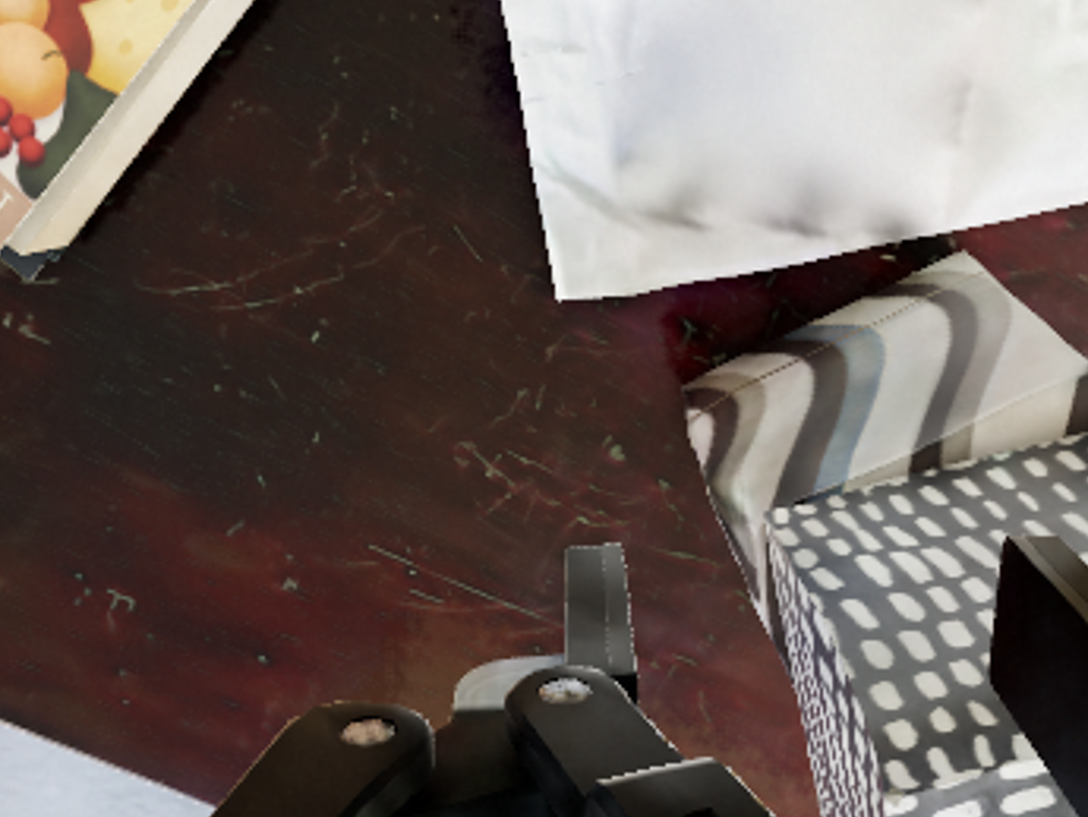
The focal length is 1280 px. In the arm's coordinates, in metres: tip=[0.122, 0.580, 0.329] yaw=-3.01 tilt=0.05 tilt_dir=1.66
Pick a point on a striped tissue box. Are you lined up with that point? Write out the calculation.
Striped tissue box: pixel (865, 408)
Where the gripper would land: (645, 188)
Offset right in the image ≈ 0.060 m
Offset up in the image ≈ -0.050 m
Image right, in the arm's axes = (cos(yaw), sin(yaw)) = (cos(-3.01), sin(-3.01)) = (-0.991, -0.131)
Image up, in the arm's axes = (-sin(yaw), cos(yaw)) = (0.131, -0.991)
Move = offset right × image right + offset up × image up = 0.060 × (-0.991, -0.131) + (-0.050) × (0.131, -0.991) = (-0.066, 0.042) m
Target = tip + move = (0.122, 0.580) + (-0.066, 0.042) = (0.056, 0.622) m
Distance to move = √((-0.066)² + 0.042²) = 0.078 m
Lined up (within 0.02 m)? 0.078 ≥ 0.02, so no
